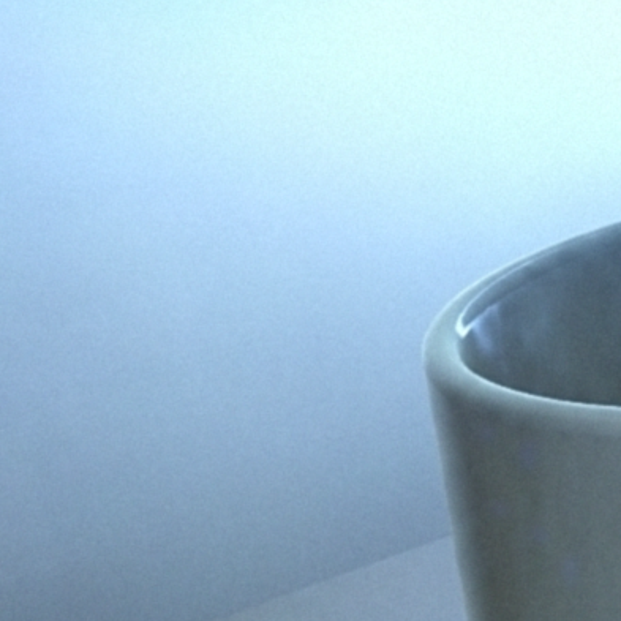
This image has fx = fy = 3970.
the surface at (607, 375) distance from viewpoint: 48 cm
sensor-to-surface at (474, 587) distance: 44 cm
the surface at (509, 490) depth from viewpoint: 42 cm
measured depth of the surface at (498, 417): 42 cm
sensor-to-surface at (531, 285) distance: 47 cm
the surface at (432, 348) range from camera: 44 cm
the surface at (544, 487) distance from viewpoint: 42 cm
